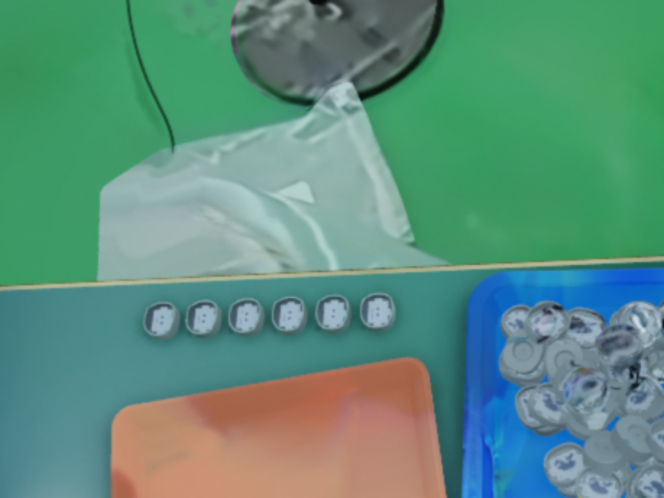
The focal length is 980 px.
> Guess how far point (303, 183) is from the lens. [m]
1.70 meters
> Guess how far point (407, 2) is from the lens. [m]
1.81 meters
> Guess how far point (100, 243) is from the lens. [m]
1.75 meters
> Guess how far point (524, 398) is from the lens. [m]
0.68 meters
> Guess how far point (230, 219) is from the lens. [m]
1.69 meters
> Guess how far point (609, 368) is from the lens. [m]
0.63 meters
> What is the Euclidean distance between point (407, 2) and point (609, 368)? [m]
1.30 meters
